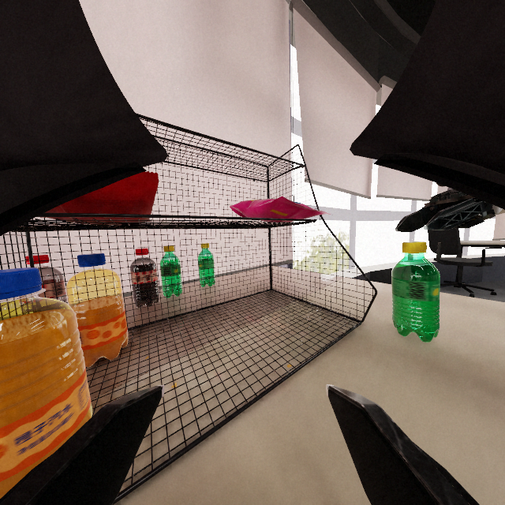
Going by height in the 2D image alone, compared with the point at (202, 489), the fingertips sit higher.
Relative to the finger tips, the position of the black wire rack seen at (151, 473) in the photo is lower.
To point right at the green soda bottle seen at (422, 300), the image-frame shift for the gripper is up.
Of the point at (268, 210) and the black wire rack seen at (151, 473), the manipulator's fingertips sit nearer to the black wire rack seen at (151, 473).
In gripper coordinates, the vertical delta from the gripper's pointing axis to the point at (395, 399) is 81 mm down.
